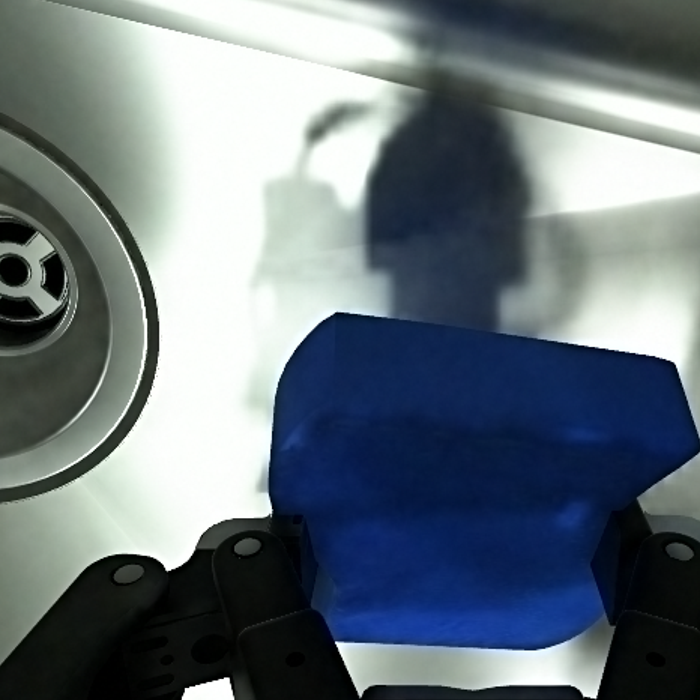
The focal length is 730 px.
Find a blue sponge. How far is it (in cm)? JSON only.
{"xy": [469, 427], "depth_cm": 11.4}
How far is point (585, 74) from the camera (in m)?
0.18
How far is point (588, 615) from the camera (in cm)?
17.9
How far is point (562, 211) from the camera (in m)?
0.20
